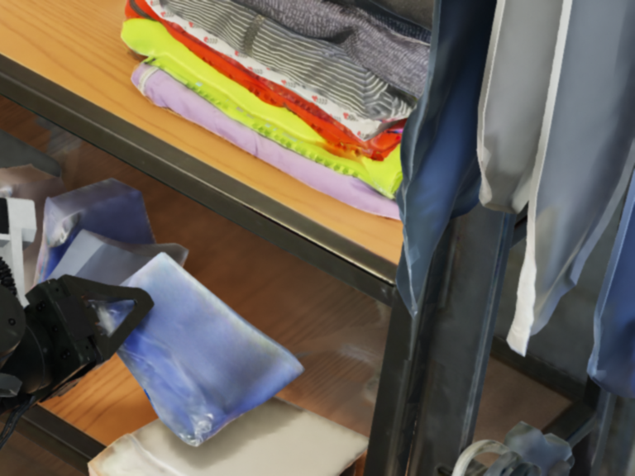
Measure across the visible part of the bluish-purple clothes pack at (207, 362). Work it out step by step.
Actual span: about 13.1 cm
Endpoints: (135, 272), (247, 412)
Span in pixels = sqrt((247 - 135)^2 + (412 - 272)^2) = 179 px
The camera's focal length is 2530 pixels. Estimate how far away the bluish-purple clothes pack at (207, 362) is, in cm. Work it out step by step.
Distance = focal length * actual span / span in pixels = 2530 * 13.1 / 179 = 185.2 cm
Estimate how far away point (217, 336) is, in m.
1.83
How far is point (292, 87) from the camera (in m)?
1.72
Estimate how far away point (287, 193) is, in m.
1.71
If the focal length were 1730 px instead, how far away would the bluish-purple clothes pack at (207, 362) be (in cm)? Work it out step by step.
Distance = focal length * actual span / span in pixels = 1730 * 13.1 / 179 = 126.6 cm
